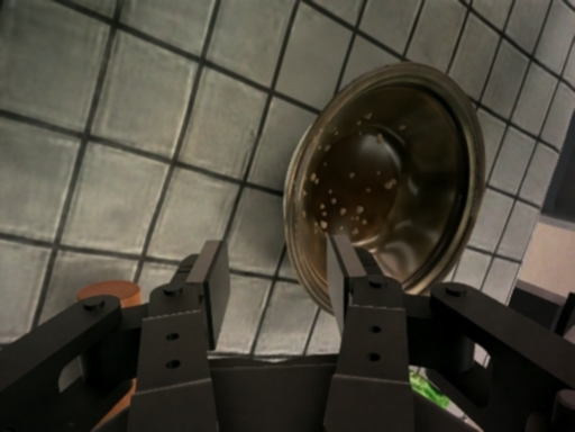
### distance from camera to the point at x=436, y=80 in centimetres? Digits only.
21.6

### Give me the range from the camera to the point at x=80, y=77. Report lengths in centimetres. Digits only.
17.6

### distance camera the point at x=29, y=282
Report lengths in centimetres. Digits only.
18.5

### What's the distance between the point at x=80, y=77 and the point at x=292, y=392 in centimetres? Digits only.
15.5

### How far away from the viewer does the point at x=54, y=187 sit in centimetres? Digits only.
17.9

### camera to the point at x=265, y=172 distance pls
Report lengths in centimetres. Digits only.
22.7

